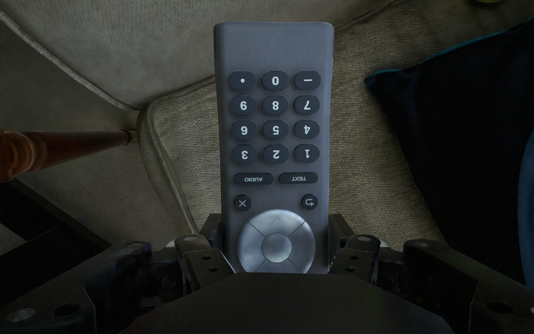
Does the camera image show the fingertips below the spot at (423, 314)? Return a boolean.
false
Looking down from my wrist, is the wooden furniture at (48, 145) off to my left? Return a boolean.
true
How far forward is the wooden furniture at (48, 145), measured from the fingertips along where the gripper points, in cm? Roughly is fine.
30 cm
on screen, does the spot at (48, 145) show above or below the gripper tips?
above
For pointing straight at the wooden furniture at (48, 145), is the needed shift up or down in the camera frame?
up
